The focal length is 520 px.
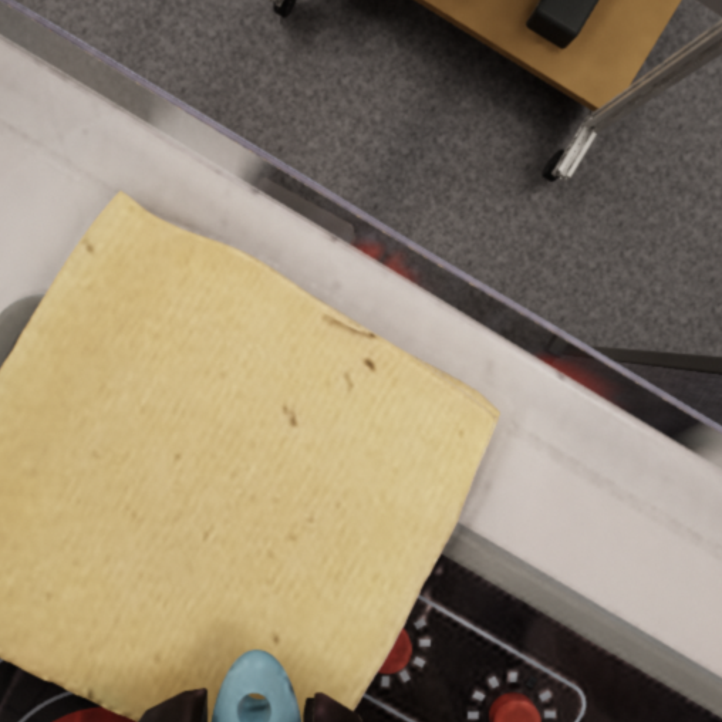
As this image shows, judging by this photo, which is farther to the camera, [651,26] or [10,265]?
[651,26]

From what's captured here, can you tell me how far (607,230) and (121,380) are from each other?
0.826 m

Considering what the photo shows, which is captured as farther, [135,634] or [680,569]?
[680,569]

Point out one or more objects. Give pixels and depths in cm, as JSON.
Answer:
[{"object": "yellow cloth", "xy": [257, 437], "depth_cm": 11.4}]

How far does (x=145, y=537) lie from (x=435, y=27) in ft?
2.734

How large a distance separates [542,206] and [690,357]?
33.1 centimetres

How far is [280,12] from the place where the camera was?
70.0 centimetres

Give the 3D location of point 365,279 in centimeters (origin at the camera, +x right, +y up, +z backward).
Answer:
(0.1, 2.0, -12.8)

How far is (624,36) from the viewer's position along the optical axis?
69.2cm

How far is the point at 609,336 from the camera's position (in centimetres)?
81.3

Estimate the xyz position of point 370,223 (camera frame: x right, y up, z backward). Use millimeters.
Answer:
(1, 25, -94)

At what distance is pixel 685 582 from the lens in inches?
5.62

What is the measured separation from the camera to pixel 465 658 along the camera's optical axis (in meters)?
0.133

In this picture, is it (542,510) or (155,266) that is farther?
(542,510)

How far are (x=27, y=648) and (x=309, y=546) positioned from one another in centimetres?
6.4

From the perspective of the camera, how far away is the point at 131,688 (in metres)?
0.111

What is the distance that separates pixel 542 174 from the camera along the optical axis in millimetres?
772

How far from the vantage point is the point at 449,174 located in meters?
0.769
